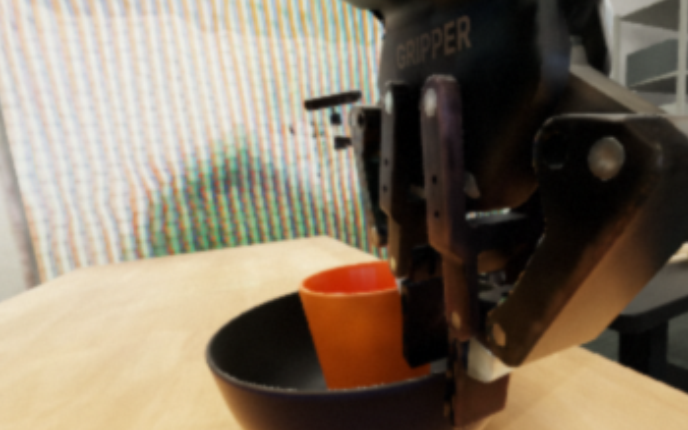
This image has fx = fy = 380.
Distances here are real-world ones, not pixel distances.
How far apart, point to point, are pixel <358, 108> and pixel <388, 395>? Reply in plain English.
Estimated: 10.8 cm.
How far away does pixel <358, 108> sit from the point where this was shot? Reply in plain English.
Roughly 15.1 cm.
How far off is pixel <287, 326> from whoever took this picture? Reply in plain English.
The camera is 27.1 cm from pixel <287, 326>.
